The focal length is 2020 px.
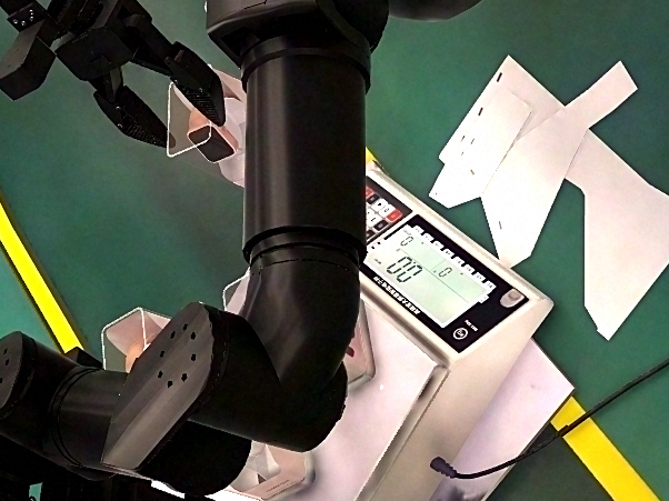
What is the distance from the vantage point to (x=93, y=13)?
1.903 meters

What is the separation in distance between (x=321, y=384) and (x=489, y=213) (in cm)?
71.6

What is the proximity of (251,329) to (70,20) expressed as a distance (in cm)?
63.4

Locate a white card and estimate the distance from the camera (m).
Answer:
(478, 170), 2.058 m

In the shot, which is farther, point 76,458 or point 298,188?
point 76,458

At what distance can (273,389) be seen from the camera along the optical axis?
132.9cm

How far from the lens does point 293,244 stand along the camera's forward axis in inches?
53.21

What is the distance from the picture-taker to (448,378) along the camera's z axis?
1.902 metres

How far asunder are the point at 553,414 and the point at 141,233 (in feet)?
2.344

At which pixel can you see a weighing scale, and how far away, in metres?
(352, 442), 1.931 metres

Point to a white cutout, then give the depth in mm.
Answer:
(551, 146), 2002 mm

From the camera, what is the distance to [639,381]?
1850 millimetres

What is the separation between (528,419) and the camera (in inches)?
75.65

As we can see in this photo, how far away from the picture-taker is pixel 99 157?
2546mm

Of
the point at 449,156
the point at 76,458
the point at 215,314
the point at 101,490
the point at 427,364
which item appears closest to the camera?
the point at 215,314

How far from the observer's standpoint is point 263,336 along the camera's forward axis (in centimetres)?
133.0

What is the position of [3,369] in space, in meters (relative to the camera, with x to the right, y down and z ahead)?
(-0.250, 0.090, 1.515)

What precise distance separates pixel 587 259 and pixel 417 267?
0.172 m

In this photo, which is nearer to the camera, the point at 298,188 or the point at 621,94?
the point at 298,188

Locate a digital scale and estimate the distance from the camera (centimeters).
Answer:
(452,314), 194.1 centimeters

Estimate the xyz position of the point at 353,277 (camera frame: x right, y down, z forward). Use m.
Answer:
(0.013, 0.018, 1.353)
